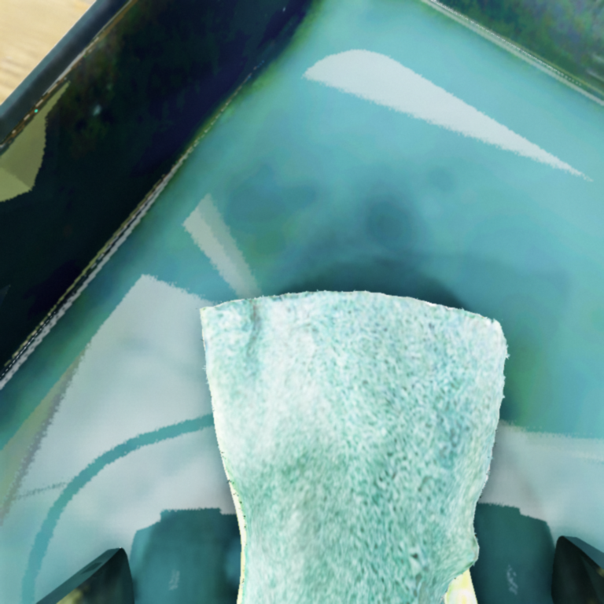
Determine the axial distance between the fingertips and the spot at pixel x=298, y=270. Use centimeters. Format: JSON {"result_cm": 3.2}
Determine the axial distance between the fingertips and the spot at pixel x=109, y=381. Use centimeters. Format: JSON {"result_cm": 2.2}
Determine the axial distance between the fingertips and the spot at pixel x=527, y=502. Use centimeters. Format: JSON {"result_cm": 0.9}
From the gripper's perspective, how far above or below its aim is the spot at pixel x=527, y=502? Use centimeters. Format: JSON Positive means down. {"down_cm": -0.9}
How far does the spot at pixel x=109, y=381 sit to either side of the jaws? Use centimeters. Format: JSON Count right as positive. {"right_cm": -4.7}
